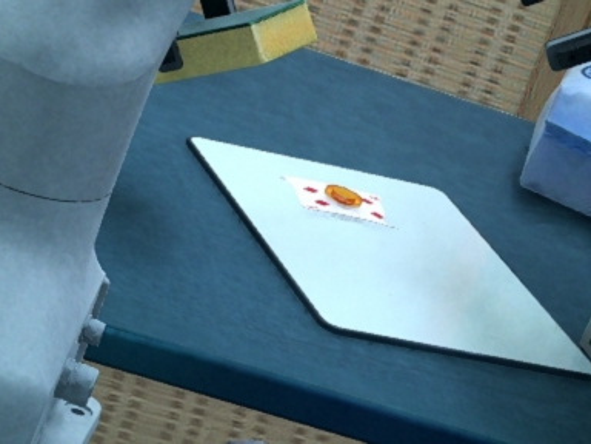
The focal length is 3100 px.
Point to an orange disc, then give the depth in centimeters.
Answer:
(342, 199), 228.2 centimeters

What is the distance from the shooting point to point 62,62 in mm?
1653

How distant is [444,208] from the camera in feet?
7.781

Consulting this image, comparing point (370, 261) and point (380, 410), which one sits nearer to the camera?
point (380, 410)

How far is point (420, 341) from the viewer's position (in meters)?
2.101

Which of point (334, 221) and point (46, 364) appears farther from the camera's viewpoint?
point (334, 221)

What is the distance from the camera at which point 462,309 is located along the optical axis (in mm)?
2187

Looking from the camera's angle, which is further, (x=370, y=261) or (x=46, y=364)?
(x=370, y=261)

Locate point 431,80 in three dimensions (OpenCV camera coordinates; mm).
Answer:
(132, -136, 2996)

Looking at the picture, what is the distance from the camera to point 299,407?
1979mm

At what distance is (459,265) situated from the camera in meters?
2.267

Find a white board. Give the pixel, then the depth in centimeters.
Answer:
(474,292), 222.8 centimeters

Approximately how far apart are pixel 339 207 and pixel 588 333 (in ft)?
0.688

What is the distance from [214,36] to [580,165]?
0.502 metres

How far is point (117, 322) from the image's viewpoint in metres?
1.954

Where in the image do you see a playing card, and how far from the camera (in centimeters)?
(373, 208), 230.9 centimeters

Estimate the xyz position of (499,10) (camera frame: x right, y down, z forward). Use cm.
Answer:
(19.6, -20.3, 297.5)

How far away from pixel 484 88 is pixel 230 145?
2.369ft

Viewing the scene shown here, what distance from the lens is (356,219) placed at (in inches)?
89.62

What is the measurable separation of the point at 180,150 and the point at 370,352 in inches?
11.72
